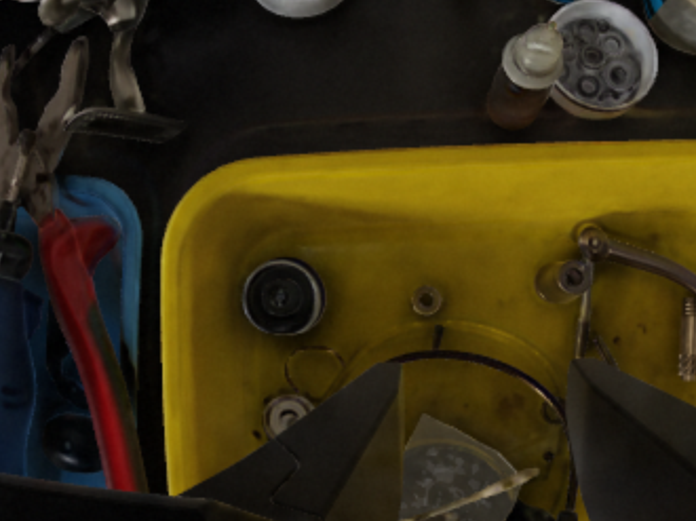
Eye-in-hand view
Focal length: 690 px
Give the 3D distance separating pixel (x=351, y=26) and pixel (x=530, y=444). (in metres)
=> around 0.185 m
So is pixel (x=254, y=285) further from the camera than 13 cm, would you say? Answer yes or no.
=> yes
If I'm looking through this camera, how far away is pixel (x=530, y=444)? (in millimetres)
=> around 254 mm
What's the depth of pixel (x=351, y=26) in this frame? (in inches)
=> around 11.1 in
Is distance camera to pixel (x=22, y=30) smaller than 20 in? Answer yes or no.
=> yes
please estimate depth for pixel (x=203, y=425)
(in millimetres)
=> around 232 mm
